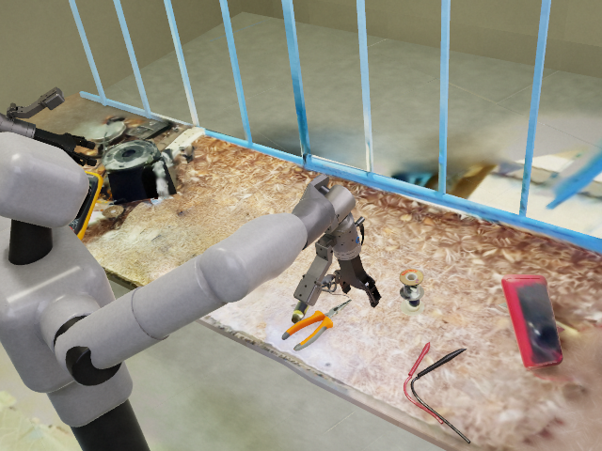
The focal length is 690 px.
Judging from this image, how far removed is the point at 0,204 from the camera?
109.3cm

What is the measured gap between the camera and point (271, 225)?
41.22 inches

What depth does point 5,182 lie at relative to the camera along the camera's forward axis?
3.561ft

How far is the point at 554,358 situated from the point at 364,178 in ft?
2.46

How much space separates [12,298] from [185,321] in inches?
12.67

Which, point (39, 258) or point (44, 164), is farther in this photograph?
point (39, 258)

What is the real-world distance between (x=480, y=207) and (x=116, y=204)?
1003mm

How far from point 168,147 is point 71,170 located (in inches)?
38.07

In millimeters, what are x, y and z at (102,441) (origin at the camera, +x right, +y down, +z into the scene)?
(-416, 454, 1459)

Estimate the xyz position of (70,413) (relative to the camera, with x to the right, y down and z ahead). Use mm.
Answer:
(-444, 363, 1337)

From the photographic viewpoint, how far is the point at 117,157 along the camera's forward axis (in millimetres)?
1918

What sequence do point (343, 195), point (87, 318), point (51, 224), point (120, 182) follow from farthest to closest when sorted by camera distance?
1. point (120, 182)
2. point (343, 195)
3. point (51, 224)
4. point (87, 318)

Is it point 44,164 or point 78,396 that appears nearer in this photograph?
point 44,164

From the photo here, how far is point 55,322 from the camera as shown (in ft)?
3.65

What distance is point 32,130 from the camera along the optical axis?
161.2cm

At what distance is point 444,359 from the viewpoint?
4.510 feet

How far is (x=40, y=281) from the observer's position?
1.16 metres
